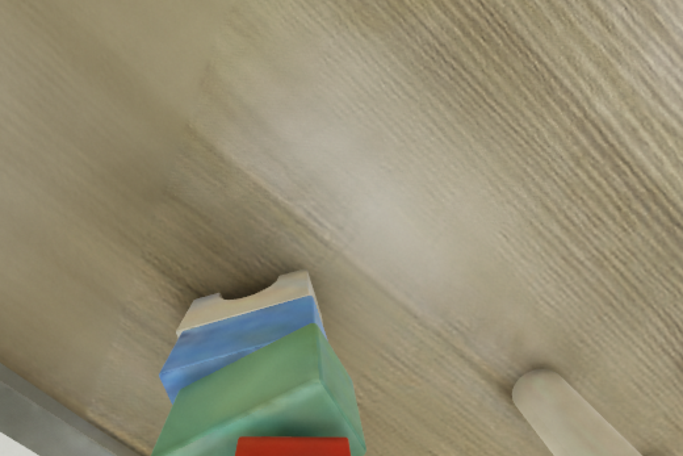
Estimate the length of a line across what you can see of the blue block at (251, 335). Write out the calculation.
True span: about 6.3 cm
Endpoints: (159, 375), (316, 308)
Apparent span = sqrt((316 - 159)^2 + (375 - 308)^2) = 171 px
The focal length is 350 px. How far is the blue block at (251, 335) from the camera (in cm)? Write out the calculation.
Depth = focal length * true span / apparent span = 350 * 6.3 / 171 = 12.9 cm
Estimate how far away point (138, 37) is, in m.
0.156
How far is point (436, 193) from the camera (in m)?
0.173
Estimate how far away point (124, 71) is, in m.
0.159
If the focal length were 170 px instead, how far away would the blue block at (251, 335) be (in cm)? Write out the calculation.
Depth = focal length * true span / apparent span = 170 * 6.3 / 171 = 6.3 cm
